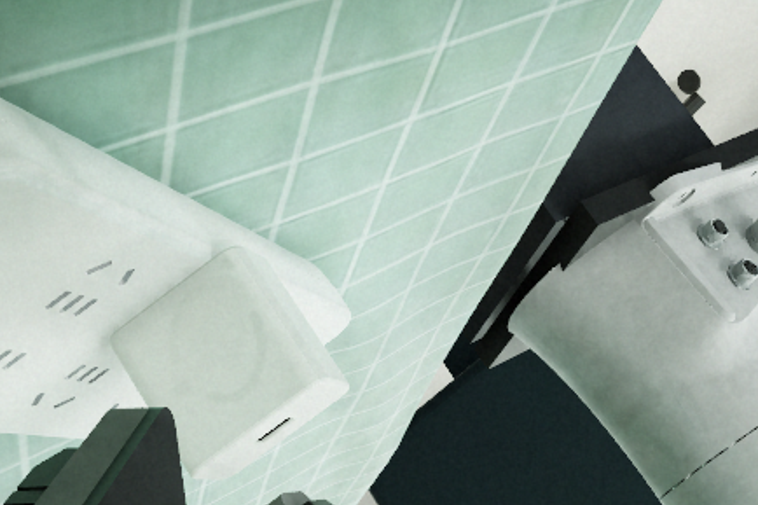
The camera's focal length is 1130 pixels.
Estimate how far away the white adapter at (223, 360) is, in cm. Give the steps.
Real span ~ 5.6 cm
Edge pixels: (174, 286), (277, 441)
Apparent span = sqrt((277 - 174)**2 + (441 - 286)**2) = 186 px
Depth = focal length * real span / apparent span = 1130 * 5.6 / 186 = 34.0 cm
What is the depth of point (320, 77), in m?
0.34
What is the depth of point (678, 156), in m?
0.68
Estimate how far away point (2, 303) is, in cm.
28.7
